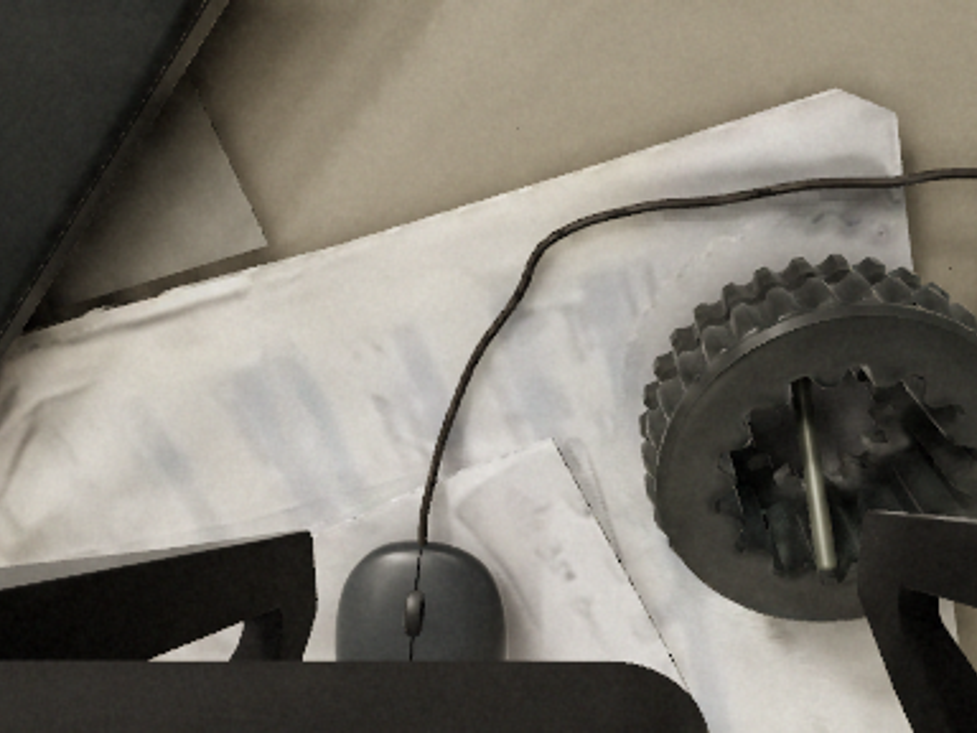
For the fingertips to meet the dark gear ring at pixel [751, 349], what sideways, vertical and forward/back shift is required, in metres? Go 0.040 meters to the right, 0.021 meters up and 0.062 meters forward.
How much lateral travel brings the tool tip in line with the silver metal pin, in metres? Looks like 0.062 meters to the right.
Can you confirm the jaws are lined up with the black mouse cable to within 0.02 meters? No.
fingertips—the spot at pixel [156, 517] distance, in metres? approx 0.186 meters
On the wrist camera, does the arm need to shift up or down to be pointed dead at the spot at pixel [782, 299]? Up, as the camera sees it.
Which way is the spot at pixel [782, 299], left or right of the gripper jaws? Pretty sure it's right.
gripper to the spot at pixel [400, 472]: go left or go right? Left, as far as I can tell.
